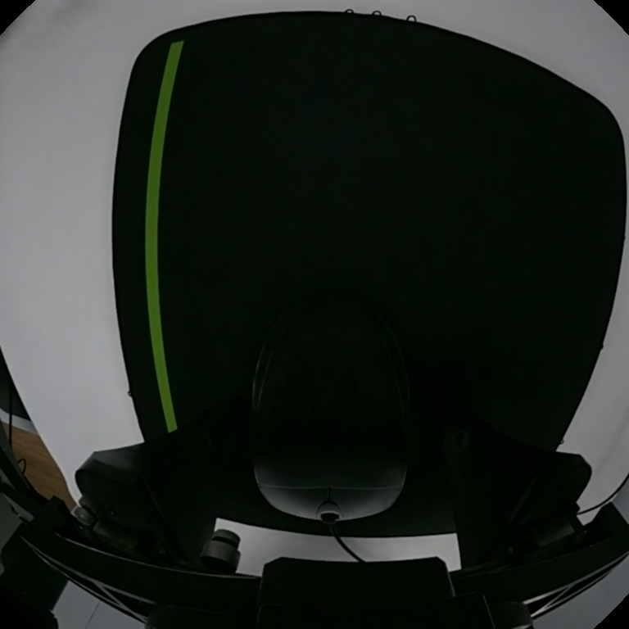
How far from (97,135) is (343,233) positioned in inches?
5.07

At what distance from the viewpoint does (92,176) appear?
99 mm

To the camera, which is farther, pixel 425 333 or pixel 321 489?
pixel 425 333

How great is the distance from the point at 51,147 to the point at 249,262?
0.145 m

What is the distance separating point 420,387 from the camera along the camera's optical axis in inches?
4.44

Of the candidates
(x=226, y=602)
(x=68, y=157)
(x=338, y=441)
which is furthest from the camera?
(x=68, y=157)

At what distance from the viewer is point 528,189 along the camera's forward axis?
0.280ft

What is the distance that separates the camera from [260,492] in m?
0.140

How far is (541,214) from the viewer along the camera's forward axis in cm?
8.8

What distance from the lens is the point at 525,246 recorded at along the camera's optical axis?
92 mm

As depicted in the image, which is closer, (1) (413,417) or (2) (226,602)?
(2) (226,602)

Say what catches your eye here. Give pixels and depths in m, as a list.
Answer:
- black mouse [300, 424]: 0.077 m

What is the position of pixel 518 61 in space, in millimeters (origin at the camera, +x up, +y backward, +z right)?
(109, -68, 88)

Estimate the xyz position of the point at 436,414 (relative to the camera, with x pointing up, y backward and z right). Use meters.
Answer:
(-0.041, -0.106, 0.050)

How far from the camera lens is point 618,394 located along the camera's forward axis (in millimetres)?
111

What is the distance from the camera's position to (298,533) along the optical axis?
0.511 ft

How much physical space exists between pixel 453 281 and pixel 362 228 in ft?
0.129

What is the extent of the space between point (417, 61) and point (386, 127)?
1.35 inches
